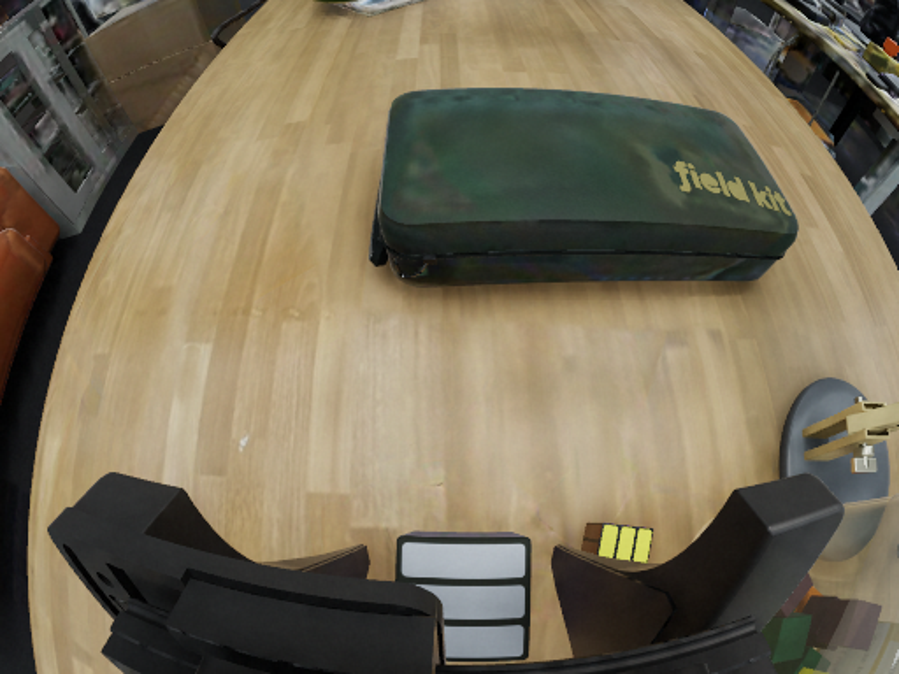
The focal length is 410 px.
| pixel (692, 295) fingertip range | 23.6 centimeters |
| the dark green case @ (666, 178) fingertip range | 23.5 centimeters |
| pixel (83, 462) fingertip range | 29.5 centimeters |
| pixel (132, 253) fingertip range | 37.4 centimeters |
